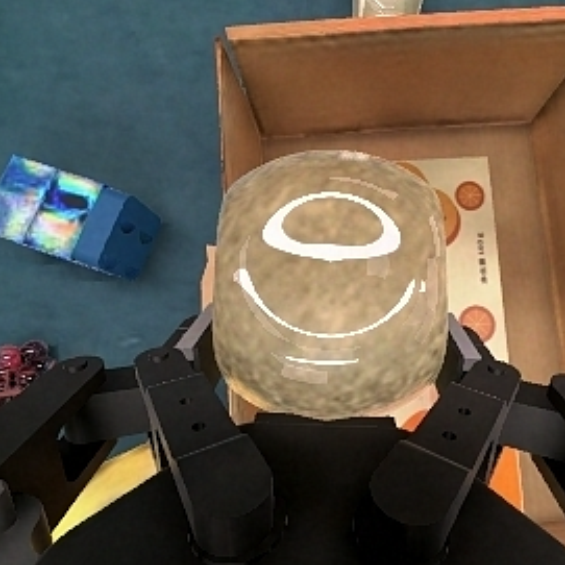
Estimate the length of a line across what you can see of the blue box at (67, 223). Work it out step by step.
Real size ≈ 6.1 cm
Opposite edges: (57, 255), (84, 177)
Size in pixels = √((84 − 57)² + (255 − 177)²) = 83 px
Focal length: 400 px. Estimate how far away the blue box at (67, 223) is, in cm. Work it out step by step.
Distance = focal length × real size / size in pixels = 400 × 6.1 / 83 = 29.4 cm
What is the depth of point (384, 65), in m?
0.29
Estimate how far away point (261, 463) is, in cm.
6.3
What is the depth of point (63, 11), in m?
0.39
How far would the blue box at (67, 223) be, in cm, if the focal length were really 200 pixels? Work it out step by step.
Distance = focal length × real size / size in pixels = 200 × 6.1 / 83 = 14.7 cm
